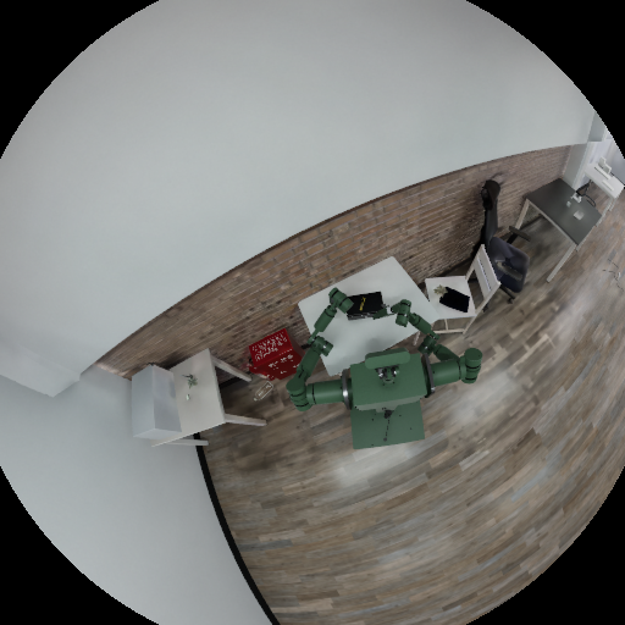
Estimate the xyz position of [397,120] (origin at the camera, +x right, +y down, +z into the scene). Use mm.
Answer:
(365, -826, 752)

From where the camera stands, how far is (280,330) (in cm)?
194.9

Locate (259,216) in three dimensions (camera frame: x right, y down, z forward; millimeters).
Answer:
(-226, -408, 949)

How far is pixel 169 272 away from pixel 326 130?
0.91 m

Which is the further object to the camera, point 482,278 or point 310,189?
point 482,278

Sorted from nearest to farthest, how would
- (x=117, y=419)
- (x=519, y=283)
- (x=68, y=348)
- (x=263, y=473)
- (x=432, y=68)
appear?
(x=432, y=68)
(x=68, y=348)
(x=117, y=419)
(x=519, y=283)
(x=263, y=473)

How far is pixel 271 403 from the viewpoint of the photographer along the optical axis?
2.23 meters

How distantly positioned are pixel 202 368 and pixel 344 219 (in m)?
1.50

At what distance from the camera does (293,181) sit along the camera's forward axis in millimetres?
872

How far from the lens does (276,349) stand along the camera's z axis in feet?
6.15

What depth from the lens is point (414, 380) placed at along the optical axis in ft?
2.84

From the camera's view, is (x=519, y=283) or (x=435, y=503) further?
(x=519, y=283)

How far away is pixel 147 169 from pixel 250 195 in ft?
1.39

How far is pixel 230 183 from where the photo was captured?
0.78m

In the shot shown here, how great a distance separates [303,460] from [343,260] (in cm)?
175.0

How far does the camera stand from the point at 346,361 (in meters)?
1.46

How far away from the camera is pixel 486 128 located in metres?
0.84

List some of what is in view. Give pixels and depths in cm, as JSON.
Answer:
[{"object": "black flat pouch", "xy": [449, 300], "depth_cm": 174.3}, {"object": "white folding chair", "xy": [487, 293], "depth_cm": 143.5}, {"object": "red box", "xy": [280, 357], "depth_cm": 188.9}]
